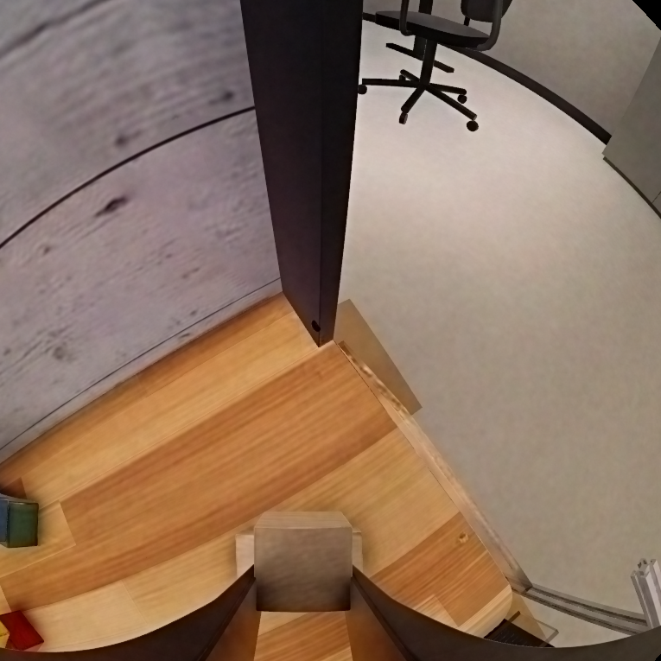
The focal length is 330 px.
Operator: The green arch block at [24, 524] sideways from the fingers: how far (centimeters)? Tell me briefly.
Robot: Roughly 17.1 centimetres left for the green arch block at [24, 524].
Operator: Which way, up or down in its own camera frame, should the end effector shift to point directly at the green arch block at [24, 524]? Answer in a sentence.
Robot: Head down to aim at the green arch block at [24, 524].
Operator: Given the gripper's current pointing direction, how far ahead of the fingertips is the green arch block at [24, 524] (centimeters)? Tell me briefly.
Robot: The green arch block at [24, 524]: 2.2 centimetres.
